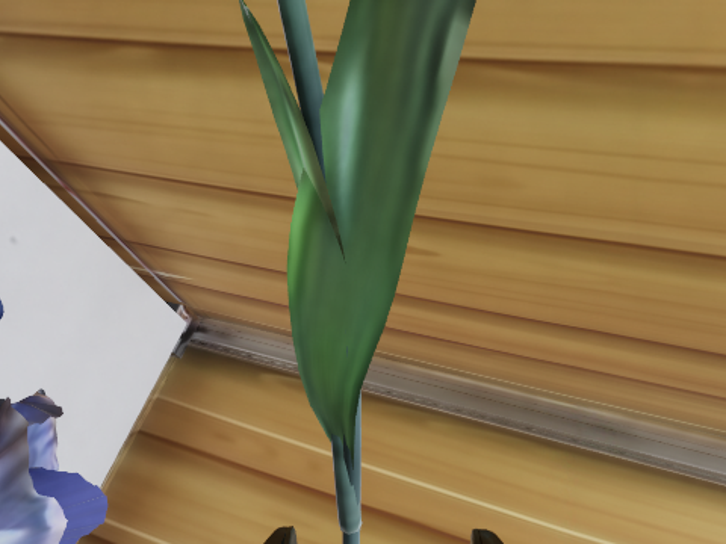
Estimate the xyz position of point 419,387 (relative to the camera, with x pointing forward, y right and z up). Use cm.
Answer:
(55.7, 6.4, -13.1)

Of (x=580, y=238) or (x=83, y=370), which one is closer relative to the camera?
(x=580, y=238)

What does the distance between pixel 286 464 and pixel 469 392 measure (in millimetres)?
227

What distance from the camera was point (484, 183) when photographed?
276mm

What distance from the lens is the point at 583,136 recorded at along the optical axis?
230 mm

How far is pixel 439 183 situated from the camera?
0.287 meters

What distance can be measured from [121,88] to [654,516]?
591mm

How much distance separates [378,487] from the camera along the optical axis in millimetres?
541

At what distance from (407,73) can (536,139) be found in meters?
0.194

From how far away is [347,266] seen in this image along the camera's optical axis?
0.274 ft

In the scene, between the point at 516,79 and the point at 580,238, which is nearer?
the point at 516,79

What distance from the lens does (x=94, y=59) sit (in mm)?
286

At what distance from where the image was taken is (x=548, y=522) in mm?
498

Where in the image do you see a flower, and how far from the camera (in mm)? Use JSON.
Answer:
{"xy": [333, 316], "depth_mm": 89}

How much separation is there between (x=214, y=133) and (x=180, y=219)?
0.139m

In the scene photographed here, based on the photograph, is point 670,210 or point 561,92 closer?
point 561,92

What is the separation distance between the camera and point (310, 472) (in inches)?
22.11

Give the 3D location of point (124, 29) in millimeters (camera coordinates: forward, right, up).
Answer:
(259, -125, 127)
